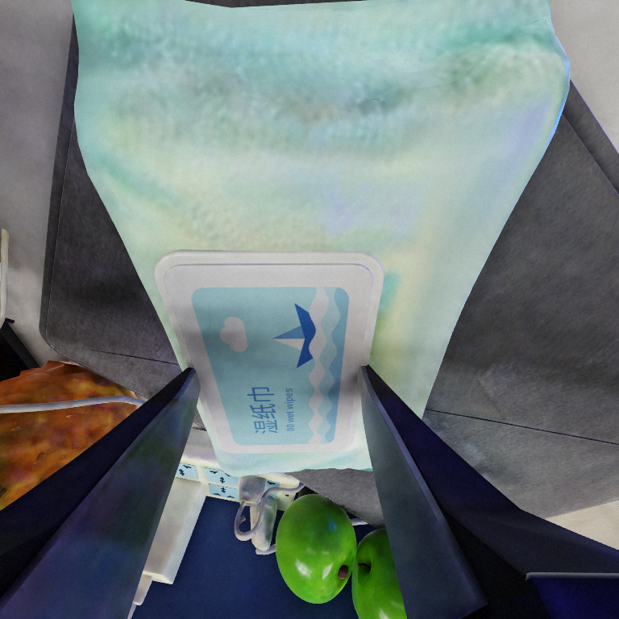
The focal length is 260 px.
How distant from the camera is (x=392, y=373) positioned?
11.1 centimetres

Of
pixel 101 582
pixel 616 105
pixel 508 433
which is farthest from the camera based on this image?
pixel 508 433

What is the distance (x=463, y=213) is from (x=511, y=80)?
0.027 metres

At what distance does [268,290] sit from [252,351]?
1.06 inches

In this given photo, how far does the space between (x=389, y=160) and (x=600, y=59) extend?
9.7cm

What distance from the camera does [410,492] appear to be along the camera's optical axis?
6.3 cm

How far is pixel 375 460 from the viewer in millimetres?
85

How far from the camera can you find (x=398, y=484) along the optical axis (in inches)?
2.74

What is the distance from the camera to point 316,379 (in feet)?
0.344

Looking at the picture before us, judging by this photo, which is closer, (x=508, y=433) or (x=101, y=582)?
(x=101, y=582)

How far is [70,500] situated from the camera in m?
0.056

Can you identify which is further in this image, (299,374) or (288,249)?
(299,374)

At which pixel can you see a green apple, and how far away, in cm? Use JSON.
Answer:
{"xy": [310, 523], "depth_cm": 23.3}

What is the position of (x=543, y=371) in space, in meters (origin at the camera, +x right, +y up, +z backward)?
(0.125, -0.033, -0.138)

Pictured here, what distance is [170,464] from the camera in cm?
8.4

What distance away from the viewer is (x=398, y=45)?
6.0 centimetres

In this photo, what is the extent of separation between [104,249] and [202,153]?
0.102 meters

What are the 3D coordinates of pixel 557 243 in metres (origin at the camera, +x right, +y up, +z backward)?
(0.096, 0.026, -0.100)
